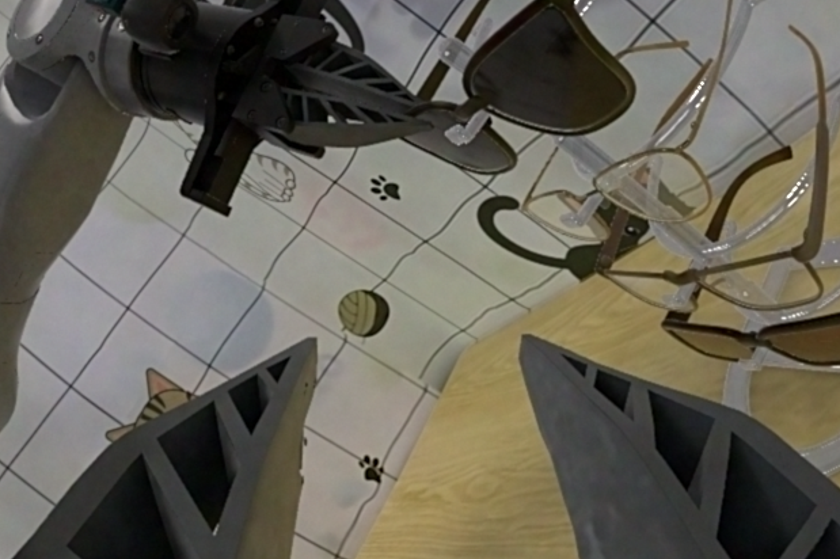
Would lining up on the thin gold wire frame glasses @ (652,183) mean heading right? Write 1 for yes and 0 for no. 1
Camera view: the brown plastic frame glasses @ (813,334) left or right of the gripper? right
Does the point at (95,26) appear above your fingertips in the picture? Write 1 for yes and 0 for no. 1
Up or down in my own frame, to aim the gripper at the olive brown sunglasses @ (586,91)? up
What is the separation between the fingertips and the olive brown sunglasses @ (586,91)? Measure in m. 0.132 m
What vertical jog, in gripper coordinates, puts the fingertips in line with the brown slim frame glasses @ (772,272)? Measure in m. 0.036 m down
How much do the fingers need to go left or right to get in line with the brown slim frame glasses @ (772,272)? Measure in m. 0.143 m to the right
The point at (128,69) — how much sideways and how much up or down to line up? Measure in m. 0.136 m to the left, 0.018 m up
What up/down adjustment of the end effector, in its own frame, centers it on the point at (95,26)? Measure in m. 0.043 m up
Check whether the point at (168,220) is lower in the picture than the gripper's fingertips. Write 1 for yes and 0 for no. 0
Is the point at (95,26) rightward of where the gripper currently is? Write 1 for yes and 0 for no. 0
